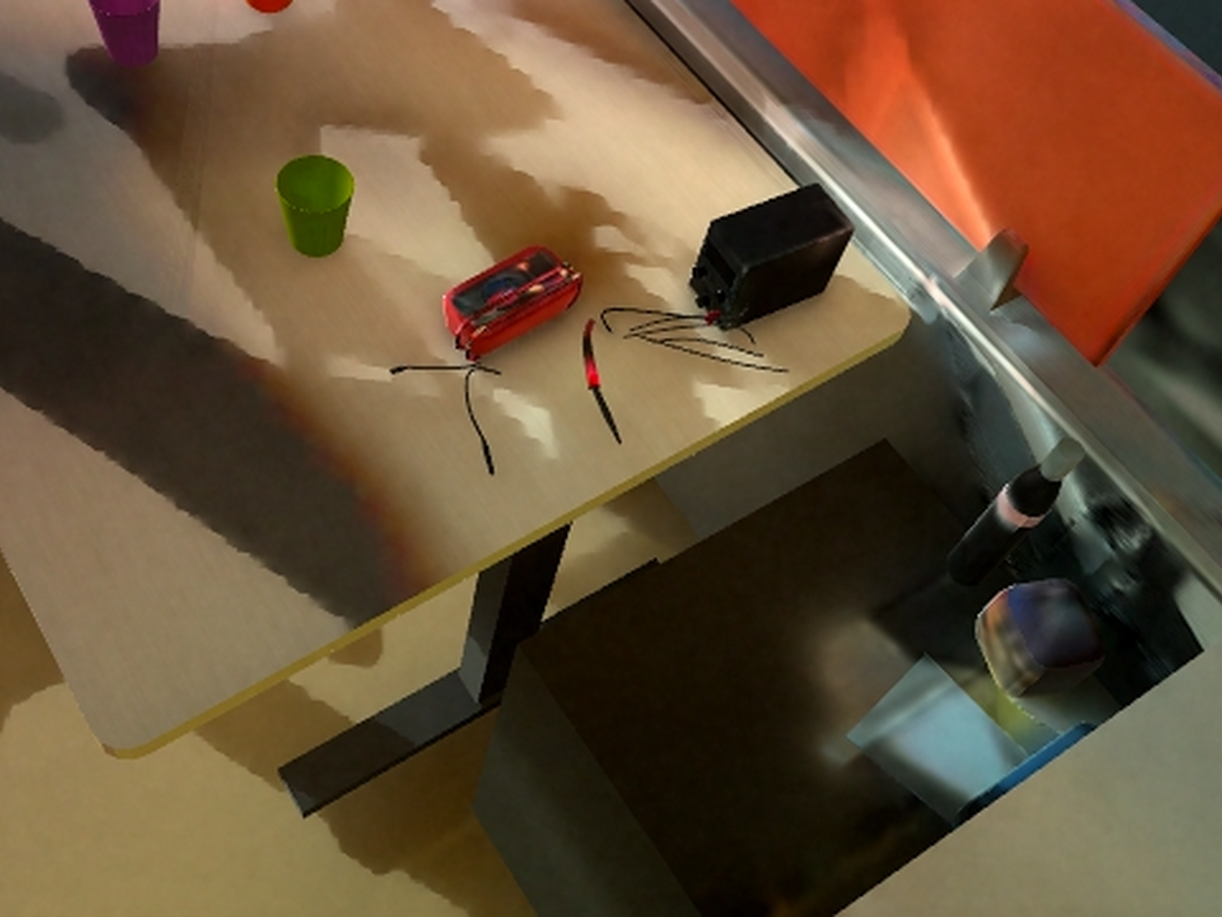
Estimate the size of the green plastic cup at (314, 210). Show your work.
Real size ≈ 10.1 cm
Endpoints: (314, 156), (314, 257)
Size in the image = 257 - 156 = 101 px
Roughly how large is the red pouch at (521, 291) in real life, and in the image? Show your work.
Real size ≈ 13.8 cm
Endpoints: (450, 332), (568, 265)
Size in the image = √((568 - 450)² + (332 - 265)²) = 136 px
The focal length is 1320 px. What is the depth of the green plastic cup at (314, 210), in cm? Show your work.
Distance from the camera = focal length · real size / size in the image = 1320 · 10.1 / 101 = 132.0 cm
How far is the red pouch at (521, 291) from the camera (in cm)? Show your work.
Distance from the camera = focal length · real size / size in the image = 1320 · 13.8 / 136 = 133.9 cm
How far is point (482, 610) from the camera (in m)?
1.643
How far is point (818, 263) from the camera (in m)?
1.341
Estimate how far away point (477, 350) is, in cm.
129.3
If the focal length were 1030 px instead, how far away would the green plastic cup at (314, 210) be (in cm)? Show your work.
Distance from the camera = focal length · real size / size in the image = 1030 · 10.1 / 101 = 103.0 cm
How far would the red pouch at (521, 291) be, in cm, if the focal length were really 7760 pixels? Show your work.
Distance from the camera = focal length · real size / size in the image = 7760 · 13.8 / 136 = 787.4 cm
